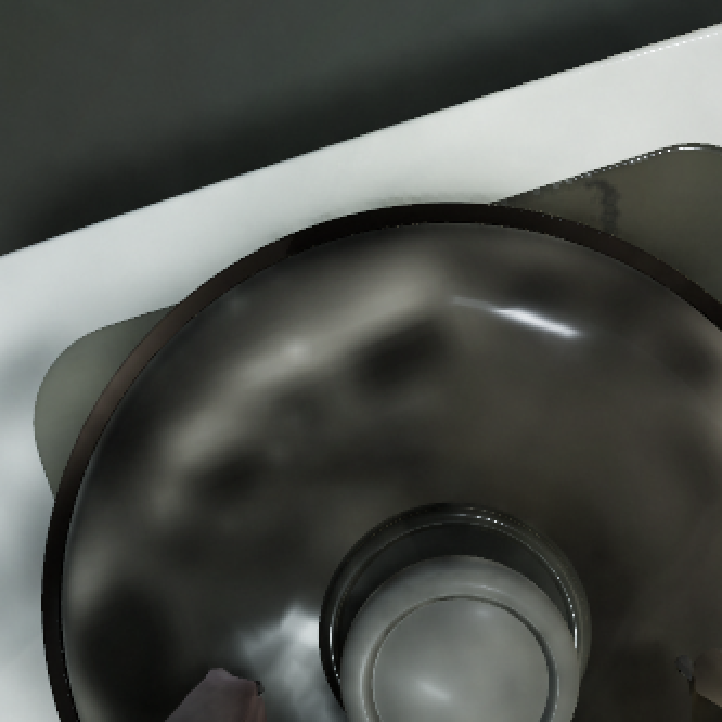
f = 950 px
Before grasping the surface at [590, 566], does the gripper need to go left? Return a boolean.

False

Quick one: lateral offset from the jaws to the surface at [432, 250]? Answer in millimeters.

Left by 4 millimeters.

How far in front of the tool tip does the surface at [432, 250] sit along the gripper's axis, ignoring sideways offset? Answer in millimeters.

41 millimeters.

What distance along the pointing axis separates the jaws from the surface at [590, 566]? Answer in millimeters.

15 millimeters.

